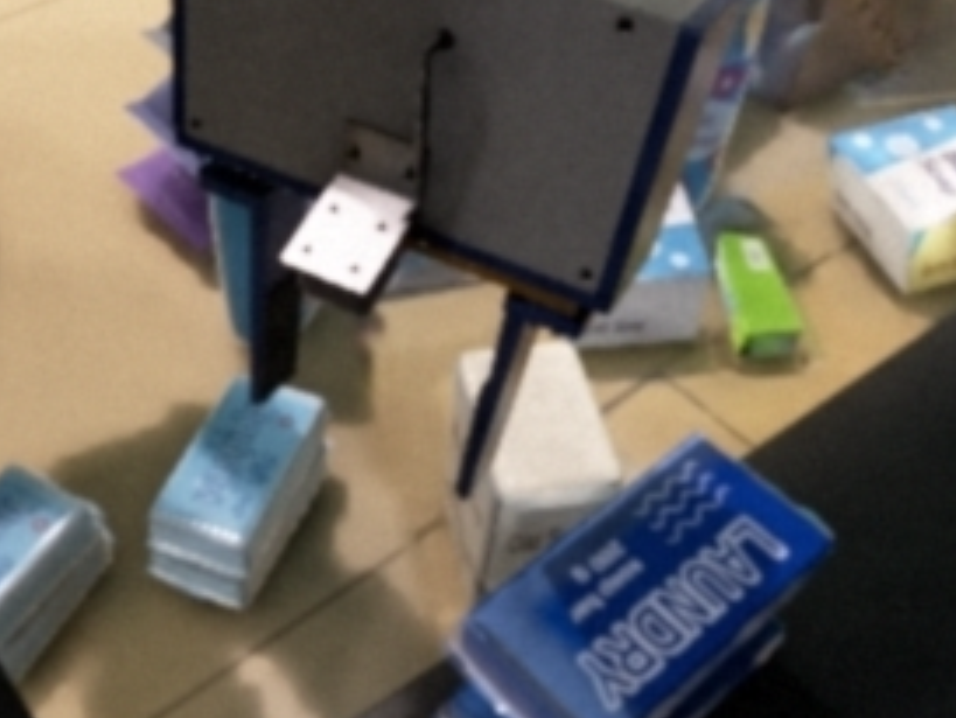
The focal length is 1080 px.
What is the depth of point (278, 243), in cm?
37.8
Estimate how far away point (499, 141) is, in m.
0.297
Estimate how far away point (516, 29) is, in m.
0.277
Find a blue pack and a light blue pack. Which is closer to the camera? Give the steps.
Blue pack: pixel (702, 583), depth ≈ 35.6 cm
Light blue pack: pixel (243, 485), depth ≈ 50.6 cm
Comparison: 35.6 < 50.6
Answer: blue pack
